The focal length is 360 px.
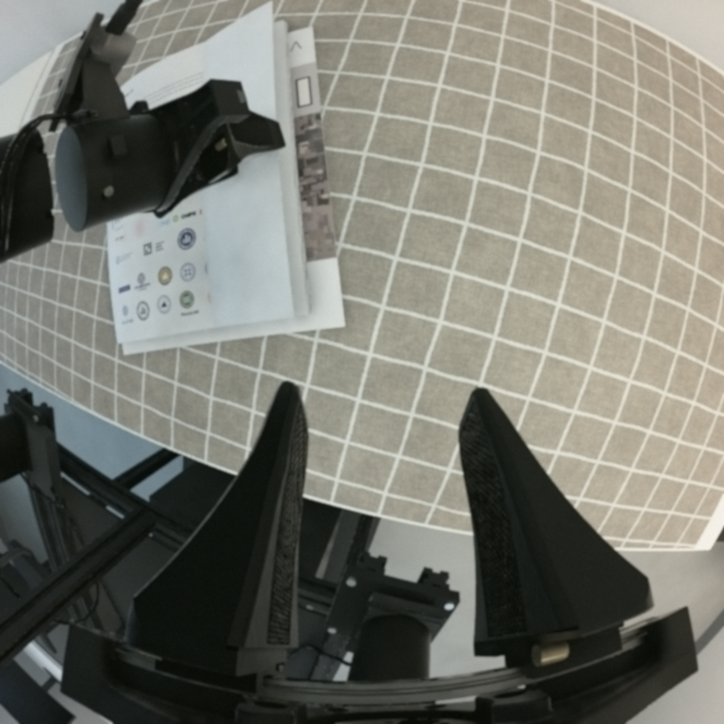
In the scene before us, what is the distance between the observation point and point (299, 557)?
2.042 ft

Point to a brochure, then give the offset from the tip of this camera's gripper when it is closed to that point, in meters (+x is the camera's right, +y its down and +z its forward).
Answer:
(314, 200), offset (-0.044, -0.140, 0.159)

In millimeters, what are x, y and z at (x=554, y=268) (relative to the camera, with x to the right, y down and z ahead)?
(149, -72, 244)

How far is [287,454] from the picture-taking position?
3.05 inches

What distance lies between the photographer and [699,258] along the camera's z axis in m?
0.21

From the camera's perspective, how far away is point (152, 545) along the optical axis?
414 millimetres

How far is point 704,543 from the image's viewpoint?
25.4 cm

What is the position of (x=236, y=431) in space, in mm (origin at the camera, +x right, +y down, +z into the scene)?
(-116, 64, 315)

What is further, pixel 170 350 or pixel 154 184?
pixel 170 350

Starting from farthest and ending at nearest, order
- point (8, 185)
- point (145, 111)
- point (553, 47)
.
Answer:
point (553, 47) > point (145, 111) > point (8, 185)

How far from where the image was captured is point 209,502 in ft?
2.29

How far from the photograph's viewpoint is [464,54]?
21.9cm

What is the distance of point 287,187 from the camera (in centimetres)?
25.5

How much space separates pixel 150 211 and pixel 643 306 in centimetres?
36.5

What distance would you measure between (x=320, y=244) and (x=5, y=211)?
21.9 cm

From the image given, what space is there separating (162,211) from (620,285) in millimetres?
347

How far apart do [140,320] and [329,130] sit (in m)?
0.23

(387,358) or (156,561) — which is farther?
(156,561)
